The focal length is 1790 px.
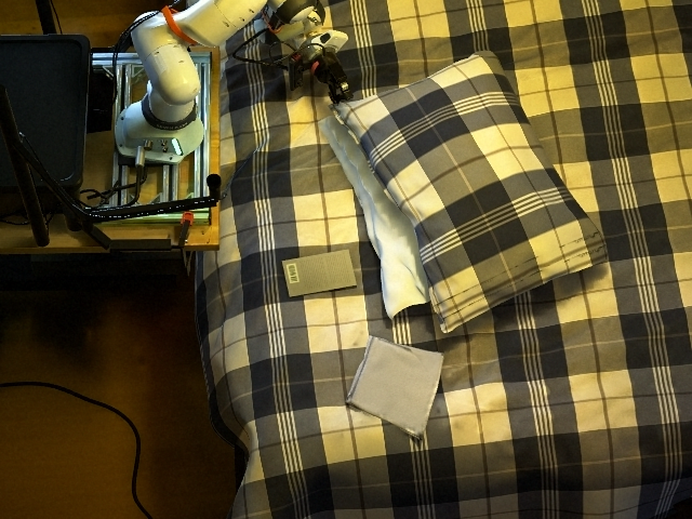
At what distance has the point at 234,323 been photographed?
4.489 m

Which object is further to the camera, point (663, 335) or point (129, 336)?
point (129, 336)

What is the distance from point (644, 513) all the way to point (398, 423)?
66.6cm

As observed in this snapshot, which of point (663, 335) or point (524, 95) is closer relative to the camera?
point (663, 335)

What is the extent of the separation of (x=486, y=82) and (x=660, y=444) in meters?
1.006

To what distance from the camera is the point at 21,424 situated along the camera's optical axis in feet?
16.412

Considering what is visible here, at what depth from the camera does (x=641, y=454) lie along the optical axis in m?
4.300

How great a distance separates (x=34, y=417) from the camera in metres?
5.012

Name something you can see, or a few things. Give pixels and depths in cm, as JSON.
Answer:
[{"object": "book", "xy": [310, 269], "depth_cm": 450.2}, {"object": "grey folded cloth", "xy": [404, 382], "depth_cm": 433.6}, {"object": "checked pillow", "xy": [471, 145], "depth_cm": 440.5}]

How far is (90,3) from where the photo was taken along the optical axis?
5.678m

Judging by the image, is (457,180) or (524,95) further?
(524,95)

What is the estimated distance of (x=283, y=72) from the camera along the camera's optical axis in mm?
4781

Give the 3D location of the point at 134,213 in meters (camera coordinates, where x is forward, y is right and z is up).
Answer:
(3.906, -0.462, 0.100)

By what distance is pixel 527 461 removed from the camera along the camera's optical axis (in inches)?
168.50

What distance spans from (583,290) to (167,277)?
125.2cm

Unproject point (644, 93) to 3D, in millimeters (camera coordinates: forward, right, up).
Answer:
(4753, 795, 441)

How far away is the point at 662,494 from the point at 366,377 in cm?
78.1

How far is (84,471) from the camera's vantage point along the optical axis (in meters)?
4.937
